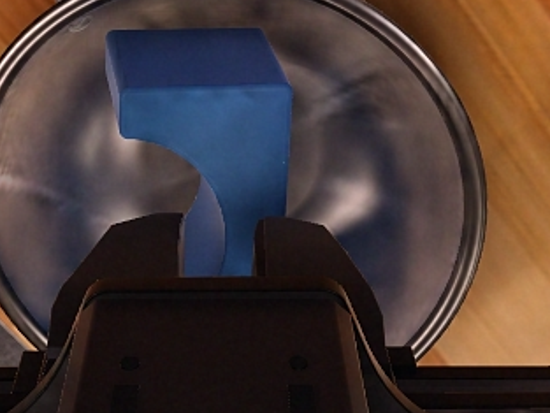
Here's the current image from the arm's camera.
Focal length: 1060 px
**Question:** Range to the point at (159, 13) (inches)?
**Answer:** 7.8 inches

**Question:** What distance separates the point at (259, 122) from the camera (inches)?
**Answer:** 7.0 inches

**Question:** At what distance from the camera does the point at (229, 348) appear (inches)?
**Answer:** 4.0 inches

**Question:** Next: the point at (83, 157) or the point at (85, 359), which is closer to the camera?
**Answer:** The point at (85, 359)

